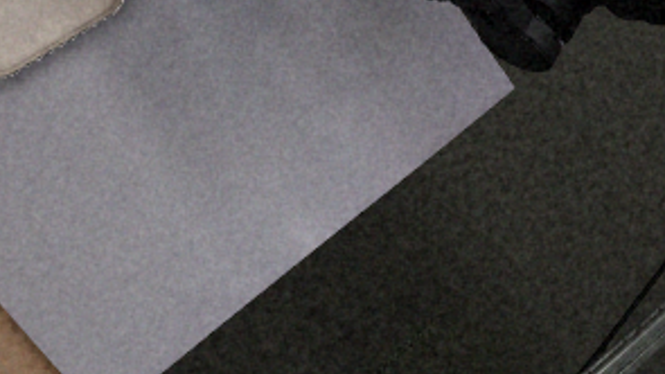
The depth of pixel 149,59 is 859 mm.
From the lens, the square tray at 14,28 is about 834 mm away.
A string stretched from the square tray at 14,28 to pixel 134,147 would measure 140 mm.
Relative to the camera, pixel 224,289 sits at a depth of 875 mm.
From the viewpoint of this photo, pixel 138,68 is 857 mm away.
